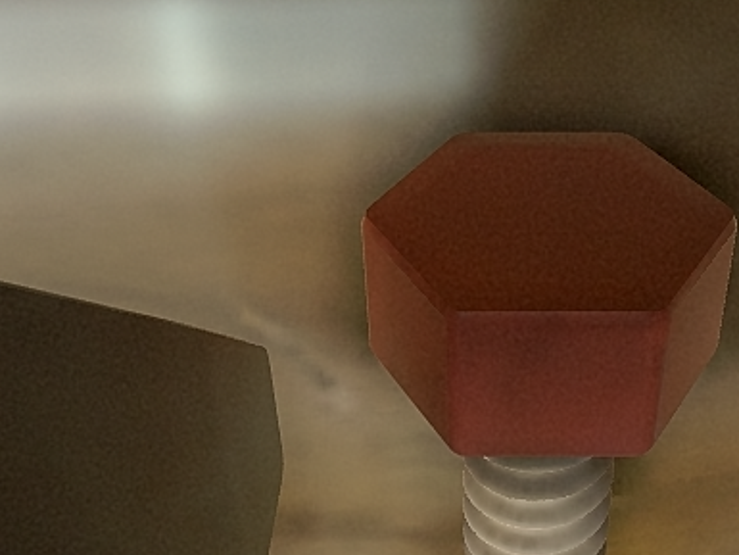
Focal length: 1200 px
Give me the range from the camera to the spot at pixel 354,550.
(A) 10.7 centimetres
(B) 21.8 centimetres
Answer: (A)
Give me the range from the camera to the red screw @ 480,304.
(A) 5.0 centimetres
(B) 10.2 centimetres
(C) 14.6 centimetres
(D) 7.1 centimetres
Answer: (D)
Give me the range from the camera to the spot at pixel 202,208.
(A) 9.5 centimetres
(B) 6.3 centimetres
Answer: (A)
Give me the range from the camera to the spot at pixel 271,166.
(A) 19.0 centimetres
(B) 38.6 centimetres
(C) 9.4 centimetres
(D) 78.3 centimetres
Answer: (C)
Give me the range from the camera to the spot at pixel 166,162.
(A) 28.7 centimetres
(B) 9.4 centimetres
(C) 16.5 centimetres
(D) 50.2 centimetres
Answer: (B)
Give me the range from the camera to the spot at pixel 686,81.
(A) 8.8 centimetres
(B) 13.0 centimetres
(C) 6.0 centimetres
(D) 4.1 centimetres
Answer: (A)
